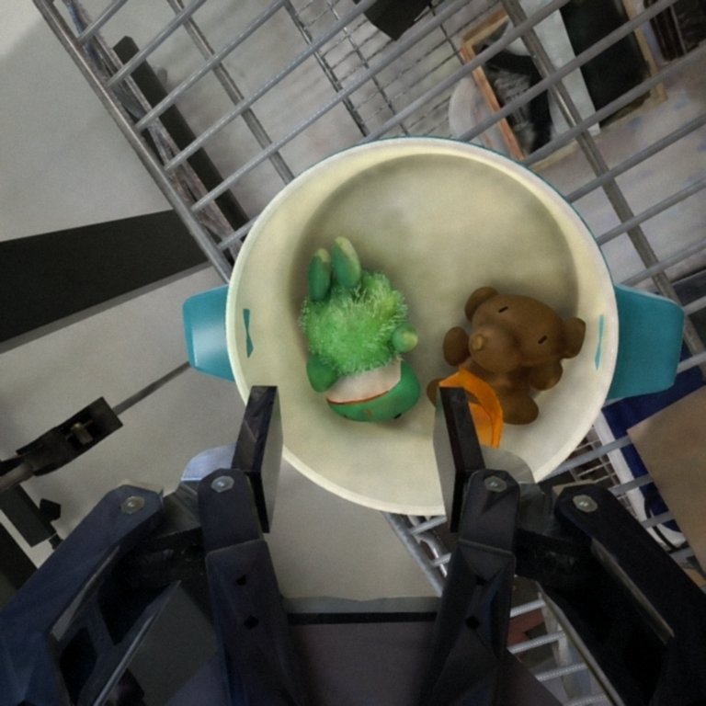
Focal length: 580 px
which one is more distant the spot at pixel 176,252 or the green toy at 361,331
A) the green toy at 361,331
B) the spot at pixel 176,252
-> B) the spot at pixel 176,252
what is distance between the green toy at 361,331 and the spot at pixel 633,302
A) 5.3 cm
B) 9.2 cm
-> B) 9.2 cm
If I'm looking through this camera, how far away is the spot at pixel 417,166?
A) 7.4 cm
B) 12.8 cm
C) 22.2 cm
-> C) 22.2 cm
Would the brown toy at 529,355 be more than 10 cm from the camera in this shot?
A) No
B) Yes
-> B) Yes
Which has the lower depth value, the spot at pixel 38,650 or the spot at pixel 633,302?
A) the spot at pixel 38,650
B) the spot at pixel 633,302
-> A) the spot at pixel 38,650
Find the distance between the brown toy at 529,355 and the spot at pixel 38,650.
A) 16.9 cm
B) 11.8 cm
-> A) 16.9 cm
